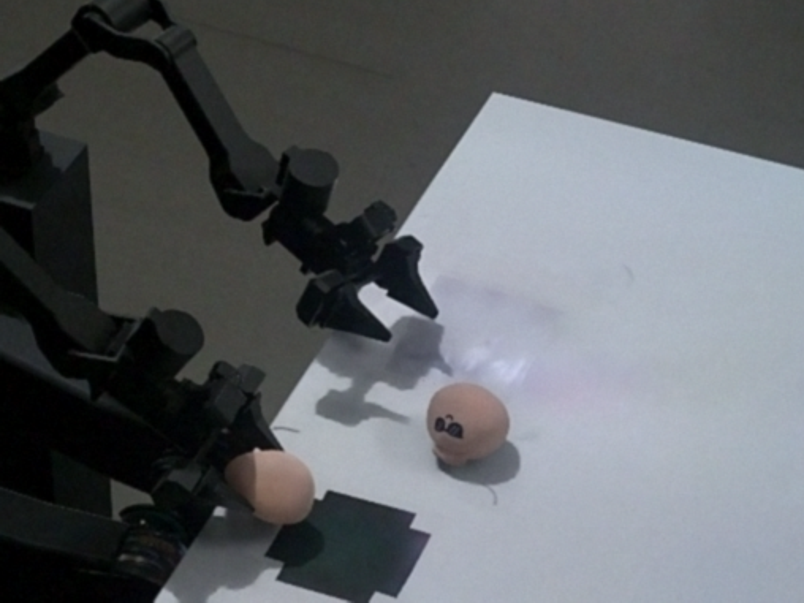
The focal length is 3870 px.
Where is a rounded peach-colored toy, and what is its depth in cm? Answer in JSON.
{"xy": [475, 421], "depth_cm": 422.2}
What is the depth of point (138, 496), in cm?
529.7
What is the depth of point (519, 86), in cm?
602.8
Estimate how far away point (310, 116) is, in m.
5.960
